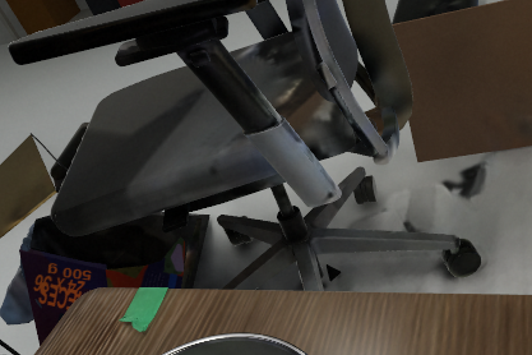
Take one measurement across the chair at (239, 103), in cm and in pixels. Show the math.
Physical size: about 62.2 cm
Edges: (77, 147), (404, 60)
Apparent size = sqrt((404 - 77)^2 + (147 - 60)^2) = 338 px
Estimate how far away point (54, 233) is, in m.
1.04
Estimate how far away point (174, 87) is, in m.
1.11
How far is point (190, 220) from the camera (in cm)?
146.1
